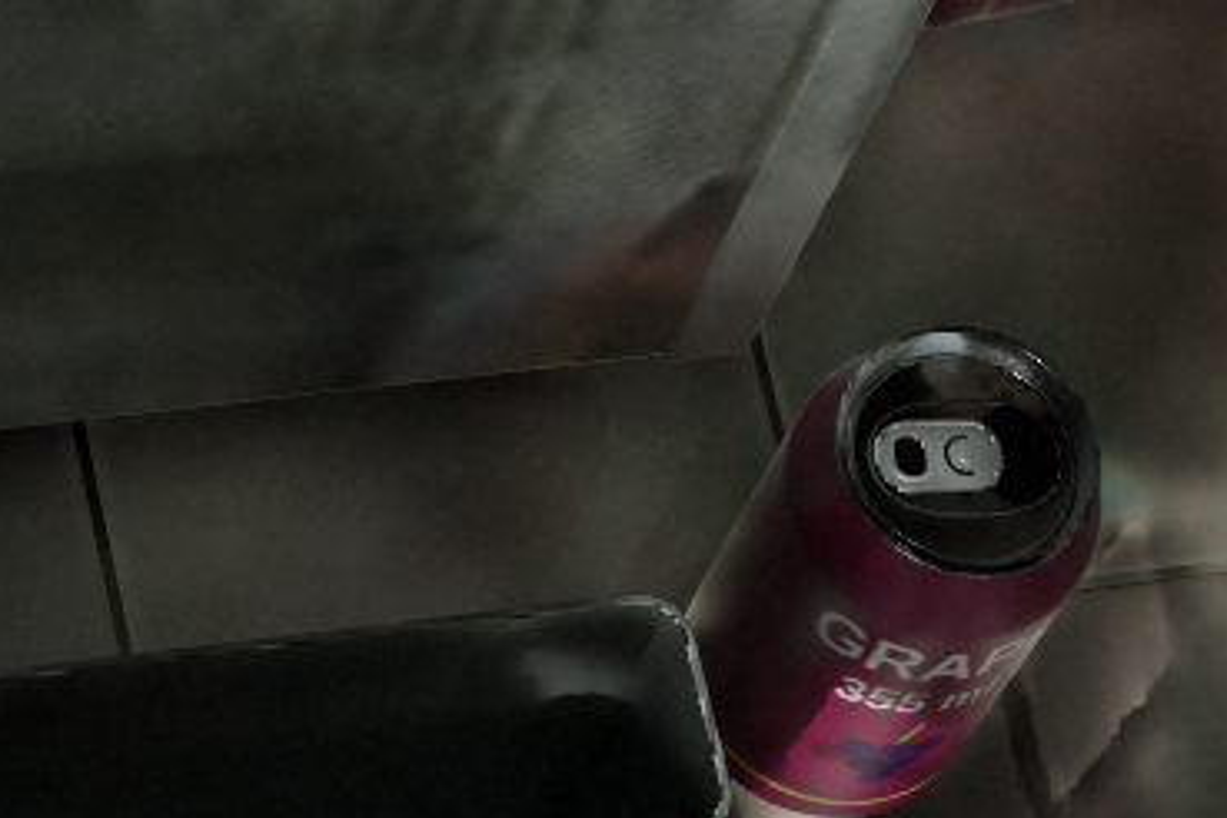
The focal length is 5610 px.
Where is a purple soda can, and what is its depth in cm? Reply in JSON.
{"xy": [926, 513], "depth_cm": 110.8}
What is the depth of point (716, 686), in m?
1.183
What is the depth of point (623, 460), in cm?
123.4
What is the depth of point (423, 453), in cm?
122.5
